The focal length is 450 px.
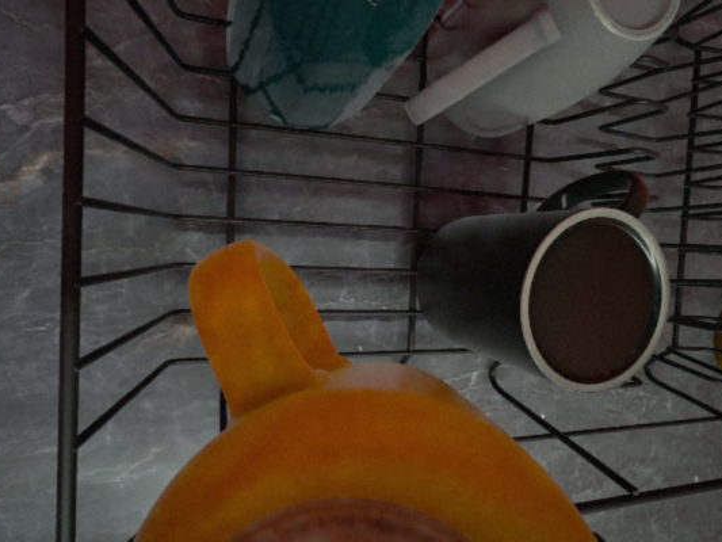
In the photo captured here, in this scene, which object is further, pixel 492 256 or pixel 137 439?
pixel 137 439

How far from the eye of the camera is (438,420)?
0.067 meters

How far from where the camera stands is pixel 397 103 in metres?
0.293

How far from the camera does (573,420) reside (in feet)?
1.175

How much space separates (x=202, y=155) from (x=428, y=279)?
5.77 inches

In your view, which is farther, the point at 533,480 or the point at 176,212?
the point at 176,212

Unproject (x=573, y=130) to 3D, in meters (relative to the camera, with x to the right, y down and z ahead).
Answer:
(0.157, -0.104, 0.339)

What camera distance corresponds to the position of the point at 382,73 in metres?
0.189

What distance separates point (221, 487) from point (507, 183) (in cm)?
30.2

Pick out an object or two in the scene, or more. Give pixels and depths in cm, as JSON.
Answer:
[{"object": "black dish rack", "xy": [75, 220], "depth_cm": 13.4}, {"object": "cup", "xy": [535, 289], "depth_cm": 18.7}]

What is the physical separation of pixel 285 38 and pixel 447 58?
11.3 cm

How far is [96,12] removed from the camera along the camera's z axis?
0.773 ft

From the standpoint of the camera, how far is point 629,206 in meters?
0.221

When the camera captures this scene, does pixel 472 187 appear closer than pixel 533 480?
No

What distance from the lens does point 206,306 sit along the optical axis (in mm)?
85

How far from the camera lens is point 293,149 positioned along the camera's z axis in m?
0.273

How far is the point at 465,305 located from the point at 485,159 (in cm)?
13.8

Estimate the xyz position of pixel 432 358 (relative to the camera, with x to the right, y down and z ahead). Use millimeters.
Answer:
(49, 60, 314)
